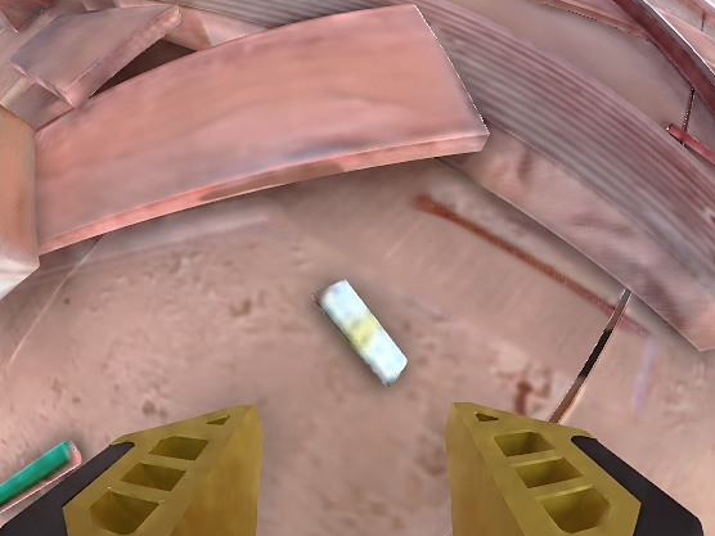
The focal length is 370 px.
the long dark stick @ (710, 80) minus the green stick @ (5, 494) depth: 0.06 m
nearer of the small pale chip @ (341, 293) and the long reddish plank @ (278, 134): The long reddish plank
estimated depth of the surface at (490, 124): 0.12 m
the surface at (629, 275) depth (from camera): 0.13 m
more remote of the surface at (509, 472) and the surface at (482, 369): The surface at (482, 369)
